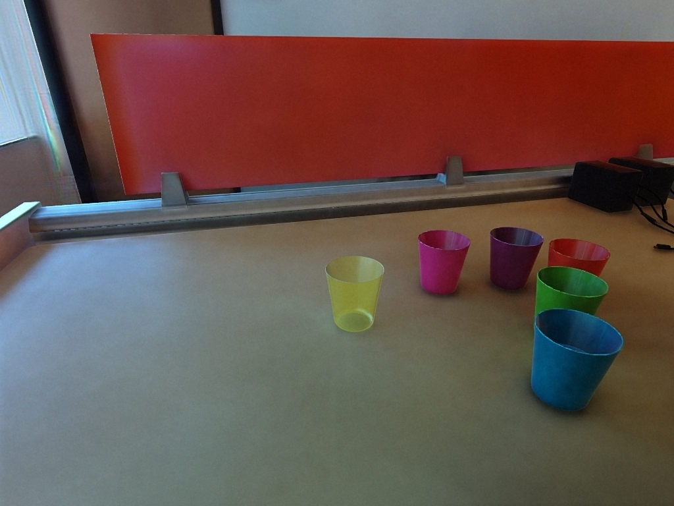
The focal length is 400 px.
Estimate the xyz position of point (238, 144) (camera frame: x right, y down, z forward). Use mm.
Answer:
(-218, -240, 880)

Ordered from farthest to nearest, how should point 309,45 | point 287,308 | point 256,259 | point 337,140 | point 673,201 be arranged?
point 673,201 > point 337,140 > point 309,45 > point 256,259 > point 287,308

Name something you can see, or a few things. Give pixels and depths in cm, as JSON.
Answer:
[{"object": "black box", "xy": [605, 188], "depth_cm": 96.7}, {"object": "purple plastic cup", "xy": [514, 246], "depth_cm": 59.4}, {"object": "blue plastic cup", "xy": [557, 363], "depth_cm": 38.8}, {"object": "pink plastic cup", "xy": [440, 245], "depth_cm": 65.4}, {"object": "yellow plastic cup", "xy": [361, 301], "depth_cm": 50.7}]

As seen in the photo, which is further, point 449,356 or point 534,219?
point 534,219

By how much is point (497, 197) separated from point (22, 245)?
43.28 inches

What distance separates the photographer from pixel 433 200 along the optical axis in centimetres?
102.3

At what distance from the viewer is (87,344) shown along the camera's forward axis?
51.8 cm

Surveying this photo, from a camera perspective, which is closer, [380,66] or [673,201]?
[380,66]

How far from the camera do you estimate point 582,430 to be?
39.1 centimetres

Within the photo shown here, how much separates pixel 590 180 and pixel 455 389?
83.0cm

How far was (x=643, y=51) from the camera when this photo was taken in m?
1.031

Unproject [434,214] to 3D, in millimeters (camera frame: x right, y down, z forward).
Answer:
(239, -94, 971)

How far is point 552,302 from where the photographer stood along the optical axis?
0.482 meters

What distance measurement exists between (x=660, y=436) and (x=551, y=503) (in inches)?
5.97

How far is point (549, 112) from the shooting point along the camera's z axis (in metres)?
1.036

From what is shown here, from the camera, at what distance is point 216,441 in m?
0.383

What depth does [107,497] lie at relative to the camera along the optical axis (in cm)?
33.2

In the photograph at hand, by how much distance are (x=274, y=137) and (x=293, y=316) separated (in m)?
0.481
